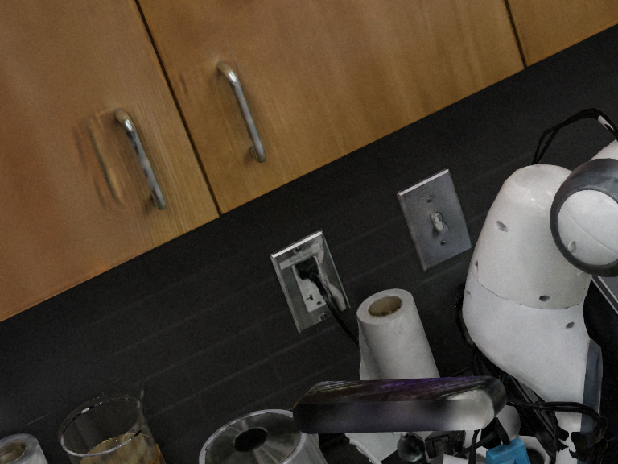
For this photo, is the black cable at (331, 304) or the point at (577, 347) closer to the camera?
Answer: point at (577, 347)
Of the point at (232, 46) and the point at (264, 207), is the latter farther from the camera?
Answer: Yes
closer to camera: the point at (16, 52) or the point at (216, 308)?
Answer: point at (16, 52)
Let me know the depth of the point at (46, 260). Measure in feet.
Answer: 7.4
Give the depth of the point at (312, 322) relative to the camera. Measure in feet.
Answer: 9.0
